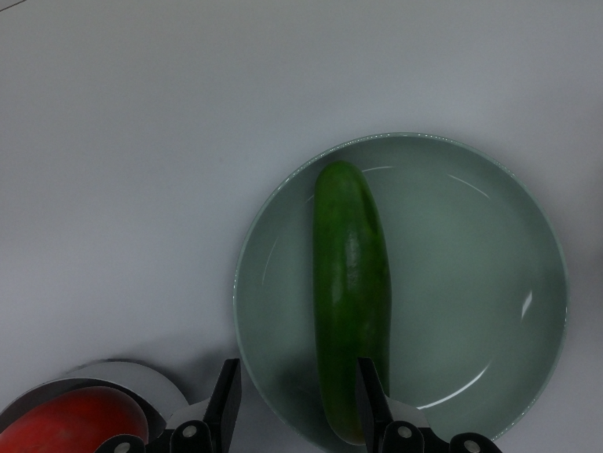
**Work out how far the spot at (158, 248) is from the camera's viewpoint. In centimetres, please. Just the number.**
22.3

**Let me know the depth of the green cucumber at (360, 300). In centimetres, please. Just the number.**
17.4

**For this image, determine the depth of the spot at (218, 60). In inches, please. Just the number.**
8.6

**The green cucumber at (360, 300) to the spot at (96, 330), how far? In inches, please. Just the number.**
7.2

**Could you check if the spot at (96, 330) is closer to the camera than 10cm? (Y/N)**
N

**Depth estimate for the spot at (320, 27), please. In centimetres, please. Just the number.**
21.7

